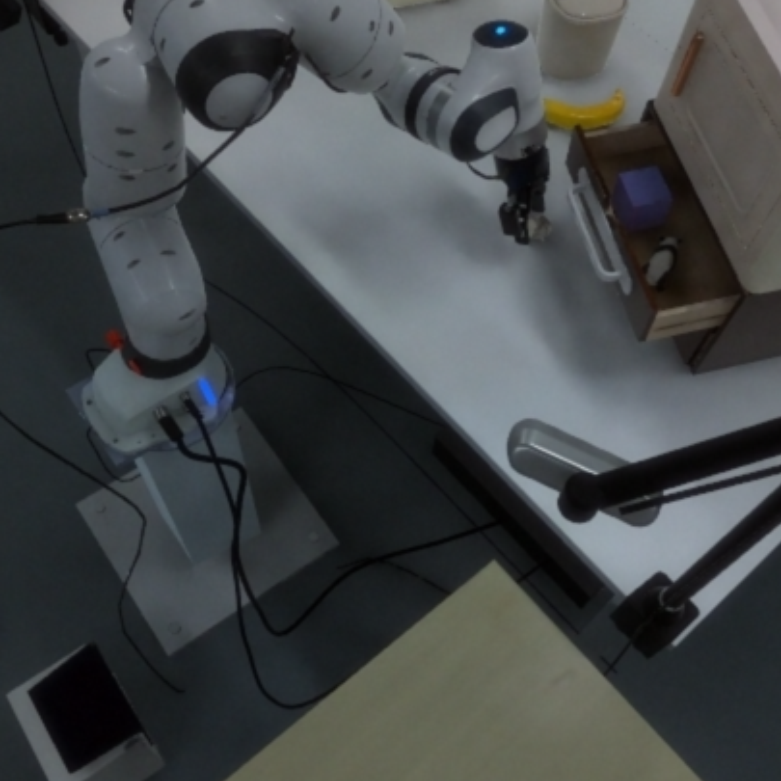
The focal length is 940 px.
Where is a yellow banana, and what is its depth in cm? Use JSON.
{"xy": [562, 110], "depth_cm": 156.9}
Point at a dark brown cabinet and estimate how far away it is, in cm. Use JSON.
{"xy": [702, 334], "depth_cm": 131.6}
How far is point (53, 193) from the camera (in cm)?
242.7
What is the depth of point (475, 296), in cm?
143.8
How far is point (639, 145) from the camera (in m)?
1.406
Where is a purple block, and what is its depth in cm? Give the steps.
Location: (650, 191)
Edges: (634, 169), (648, 227)
Size in pixels = sqrt((648 - 634)**2 + (227 - 169)**2) = 60 px
True size ~ 8.4 cm
Depth = focal length * true size / size in pixels = 940 * 8.4 / 60 = 131.6 cm
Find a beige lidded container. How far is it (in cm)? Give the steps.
Location: (569, 2)
Edges: (540, 17), (619, 28)
Size in pixels = sqrt((619 - 540)**2 + (28 - 17)**2) = 80 px
True size ~ 13.3 cm
Depth = focal length * true size / size in pixels = 940 * 13.3 / 80 = 156.3 cm
